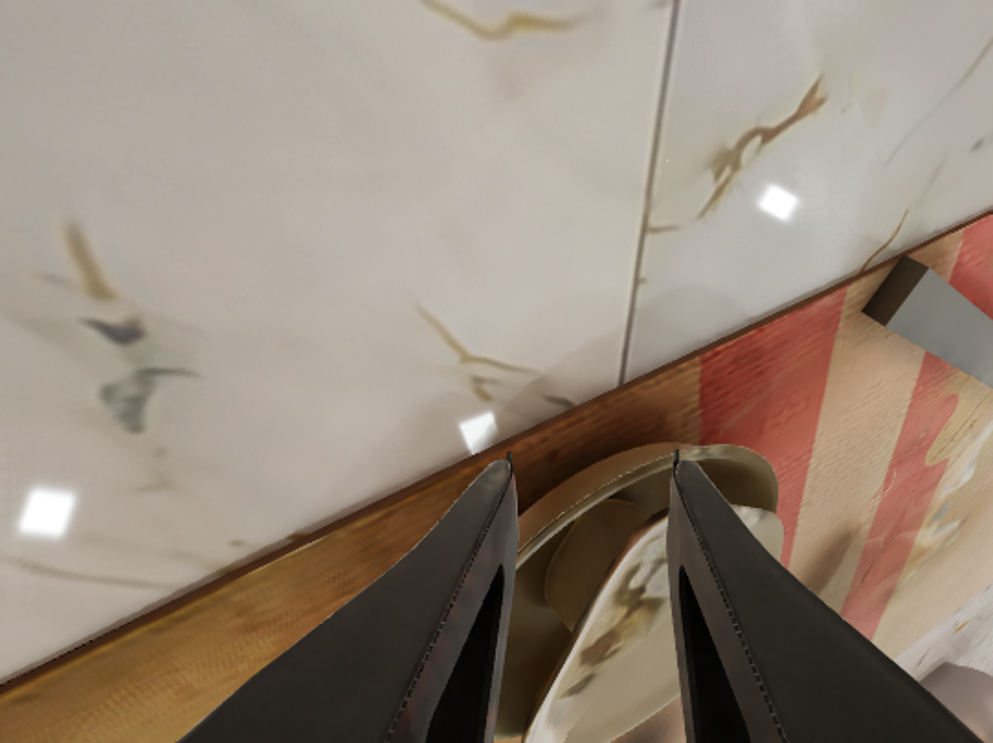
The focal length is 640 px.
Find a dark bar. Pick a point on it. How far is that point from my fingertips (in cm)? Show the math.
Where the fingertips would meet: pixel (591, 485), depth ≈ 12.0 cm
Dark bar: pixel (900, 305), depth ≈ 30.4 cm
Forward = object depth - fingertip depth = 30.4 - 12.0 = 18.4 cm
Right of the fingertips ≈ 14.7 cm
Down from the fingertips ≈ -3.3 cm
Straight-line distance = √(forward² + right² + down²) = √(18.4² + 14.7² + (-3.3)²) = 23.8 cm
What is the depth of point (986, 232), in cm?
34.4
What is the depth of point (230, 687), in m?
0.23
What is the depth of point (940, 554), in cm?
67.1
